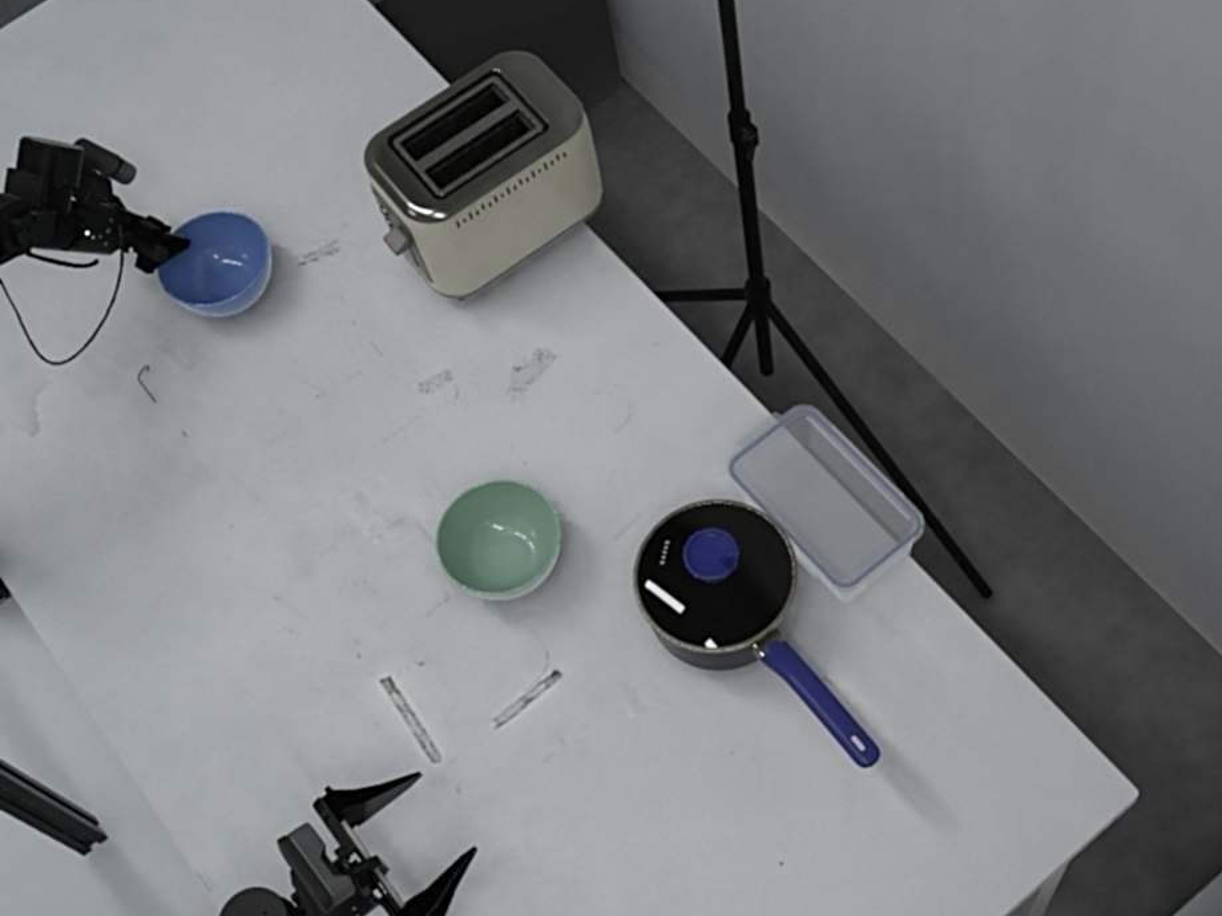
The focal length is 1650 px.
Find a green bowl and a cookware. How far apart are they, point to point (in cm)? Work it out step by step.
Green bowl: at (508, 531), depth: about 174.8 cm
Cookware: at (747, 581), depth: about 160.5 cm
Difference across the image: about 25.2 cm
Depth difference = 174.8 - 160.5 = 14.3 cm
Total distance = sqrt(difference across the image^2 + depth difference^2) = sqrt(25.2^2 + 14.3^2) = 29.0 cm
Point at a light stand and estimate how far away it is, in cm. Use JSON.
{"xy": [738, 117], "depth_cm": 187.9}
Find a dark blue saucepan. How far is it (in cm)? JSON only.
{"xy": [802, 674], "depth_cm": 156.0}
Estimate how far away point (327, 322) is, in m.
1.899
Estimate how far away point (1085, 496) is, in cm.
244.0
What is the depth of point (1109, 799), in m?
1.568
